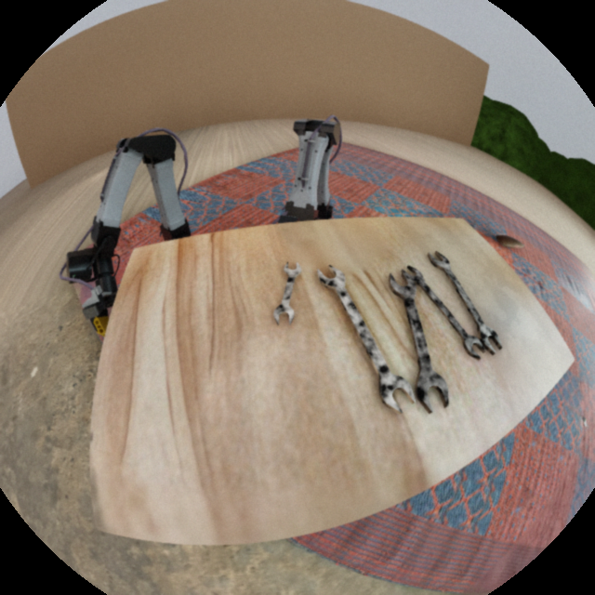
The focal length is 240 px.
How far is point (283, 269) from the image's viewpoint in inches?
11.53

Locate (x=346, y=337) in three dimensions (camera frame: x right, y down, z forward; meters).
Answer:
(0.048, 0.039, 0.233)

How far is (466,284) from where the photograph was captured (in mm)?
292

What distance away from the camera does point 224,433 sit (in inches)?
6.57

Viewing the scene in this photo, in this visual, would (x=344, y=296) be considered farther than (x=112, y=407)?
Yes

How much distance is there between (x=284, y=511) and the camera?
0.128 meters

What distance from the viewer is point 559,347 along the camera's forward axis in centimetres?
21.5

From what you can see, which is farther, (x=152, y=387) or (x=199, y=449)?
(x=152, y=387)

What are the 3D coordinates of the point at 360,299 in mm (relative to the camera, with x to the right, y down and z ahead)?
(70, 3, 265)

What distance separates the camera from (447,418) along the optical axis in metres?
0.174

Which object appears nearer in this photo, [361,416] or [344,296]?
[361,416]

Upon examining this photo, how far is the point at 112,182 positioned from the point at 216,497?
0.585 meters

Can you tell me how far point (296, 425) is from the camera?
0.175 meters

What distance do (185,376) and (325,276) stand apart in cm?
18.9

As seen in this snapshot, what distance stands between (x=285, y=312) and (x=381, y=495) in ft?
0.630

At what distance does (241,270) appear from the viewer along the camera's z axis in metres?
0.290

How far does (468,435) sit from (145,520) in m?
0.287
